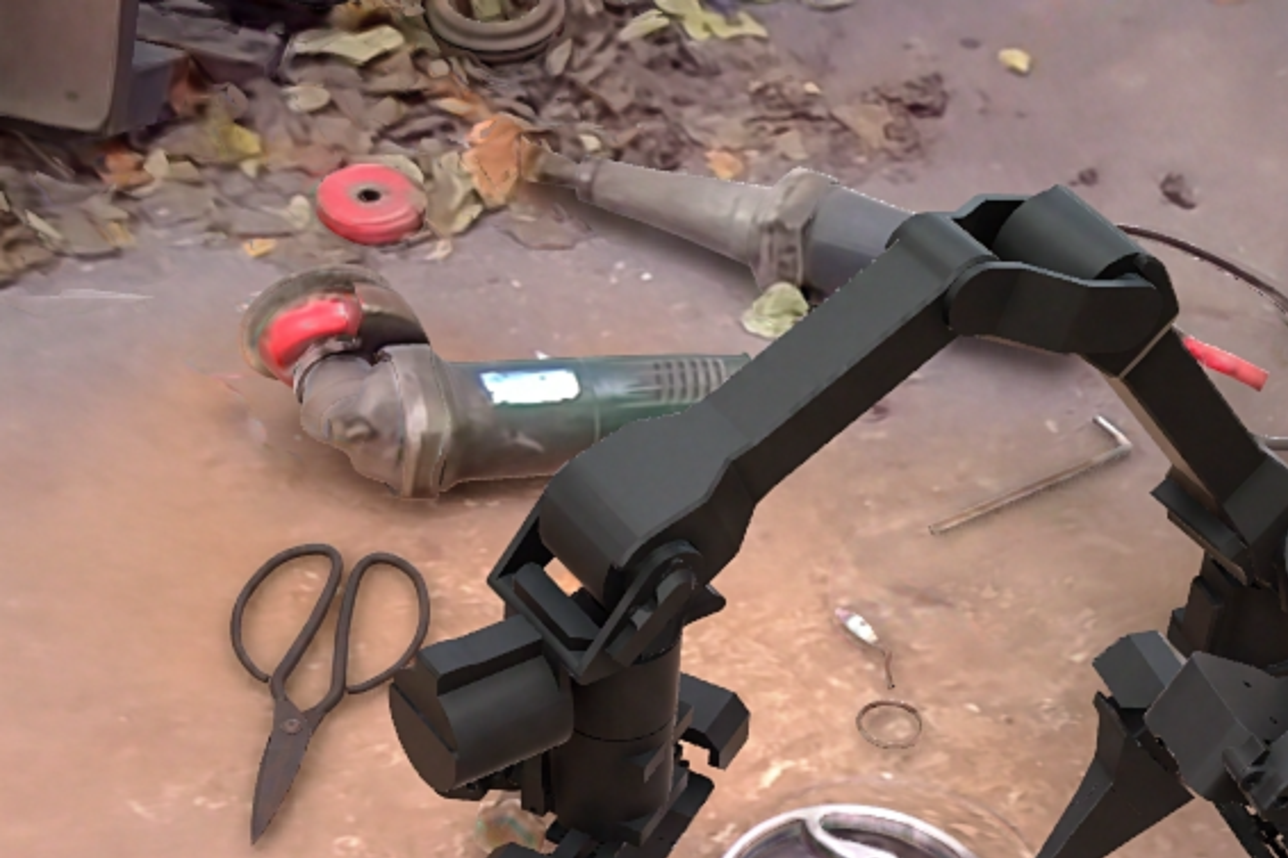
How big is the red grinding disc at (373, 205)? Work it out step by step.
Real size ~ 6.8 cm
Edge pixels: (316, 205), (427, 205)
Size in the image = 427 - 316 = 111 px
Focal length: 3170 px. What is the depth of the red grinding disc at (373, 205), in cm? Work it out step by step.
Distance from the camera = focal length * real size / size in the image = 3170 * 6.8 / 111 = 194.2 cm
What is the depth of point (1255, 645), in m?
1.729
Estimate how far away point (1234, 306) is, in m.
2.035
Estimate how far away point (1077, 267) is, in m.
1.433
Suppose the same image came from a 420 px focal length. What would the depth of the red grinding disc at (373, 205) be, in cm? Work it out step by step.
Distance from the camera = focal length * real size / size in the image = 420 * 6.8 / 111 = 25.7 cm
